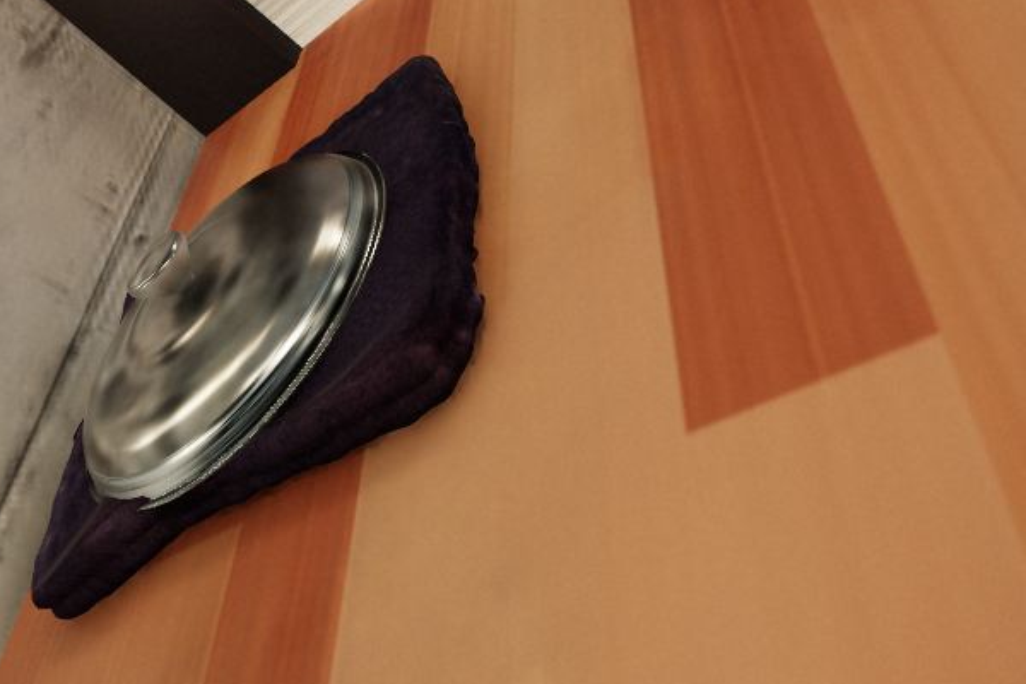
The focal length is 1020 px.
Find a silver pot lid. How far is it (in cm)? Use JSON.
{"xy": [229, 327], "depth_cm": 18.9}
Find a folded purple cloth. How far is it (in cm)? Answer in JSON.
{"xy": [433, 206], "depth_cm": 18.6}
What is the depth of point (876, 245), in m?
0.122
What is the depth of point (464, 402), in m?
0.160
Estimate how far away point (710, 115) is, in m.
0.160
